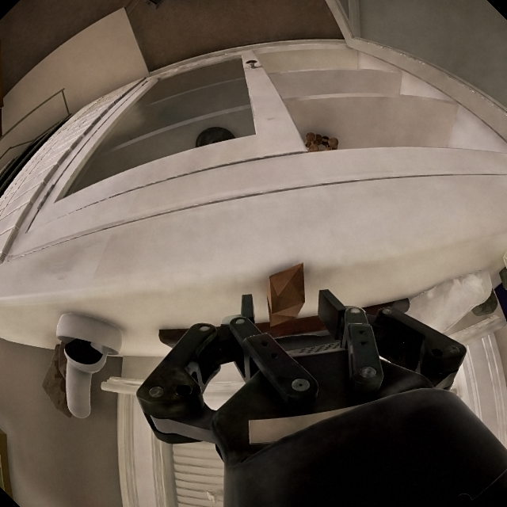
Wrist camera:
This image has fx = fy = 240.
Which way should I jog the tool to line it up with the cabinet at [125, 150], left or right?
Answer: From what I can see, left.
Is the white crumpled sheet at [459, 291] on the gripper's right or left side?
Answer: Right, I think.
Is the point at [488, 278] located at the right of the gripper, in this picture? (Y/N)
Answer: Y
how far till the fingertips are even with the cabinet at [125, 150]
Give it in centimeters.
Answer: 26.9 centimeters forward.
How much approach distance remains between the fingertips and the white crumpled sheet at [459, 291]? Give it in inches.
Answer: About 1.2 inches.
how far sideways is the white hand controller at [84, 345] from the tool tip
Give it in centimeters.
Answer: Roughly 24.8 centimeters to the left for the white hand controller at [84, 345].
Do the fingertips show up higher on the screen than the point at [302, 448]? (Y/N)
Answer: Y.
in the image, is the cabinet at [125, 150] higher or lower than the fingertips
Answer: In the image, the cabinet at [125, 150] appears higher than the fingertips.
